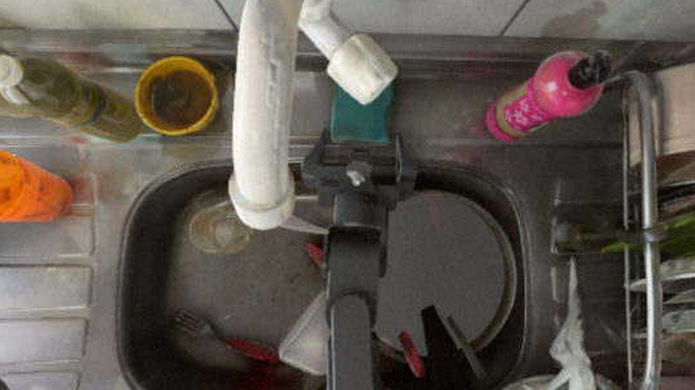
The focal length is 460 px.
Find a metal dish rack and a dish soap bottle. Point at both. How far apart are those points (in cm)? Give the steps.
Metal dish rack: pixel (651, 358), depth ≈ 45.5 cm
Dish soap bottle: pixel (61, 87), depth ≈ 46.1 cm
Gap across the image ≈ 64.3 cm
Depth gap = 46.1 − 45.5 = 0.6 cm
Distance = √(gap across the image² + depth gap²) = √(64.3² + 0.6²) = 64.3 cm
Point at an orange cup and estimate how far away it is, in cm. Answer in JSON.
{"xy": [3, 196], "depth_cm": 58.4}
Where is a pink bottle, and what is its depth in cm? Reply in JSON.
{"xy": [508, 118], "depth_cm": 58.2}
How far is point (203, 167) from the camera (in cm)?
65.1
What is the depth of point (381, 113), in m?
0.637
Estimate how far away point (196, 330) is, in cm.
73.0
